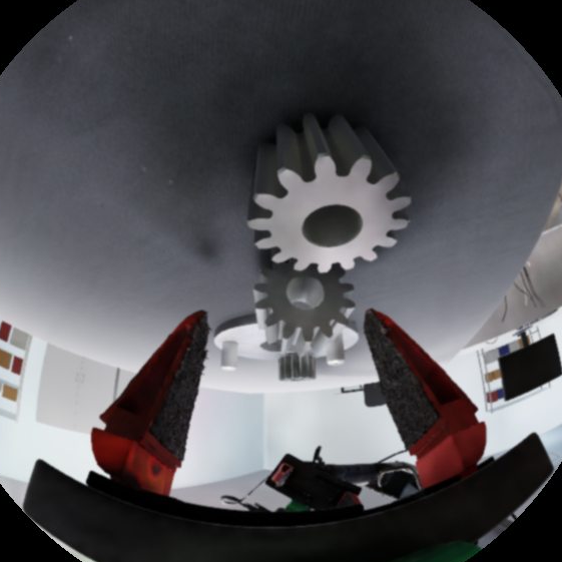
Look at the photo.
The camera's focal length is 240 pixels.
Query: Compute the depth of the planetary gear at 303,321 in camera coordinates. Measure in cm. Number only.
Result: 8.8
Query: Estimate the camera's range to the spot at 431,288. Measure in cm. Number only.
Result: 14.1
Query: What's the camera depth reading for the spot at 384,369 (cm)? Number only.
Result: 7.9
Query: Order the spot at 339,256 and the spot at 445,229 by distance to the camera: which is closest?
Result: spot at 339,256
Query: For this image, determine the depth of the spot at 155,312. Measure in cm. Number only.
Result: 16.8
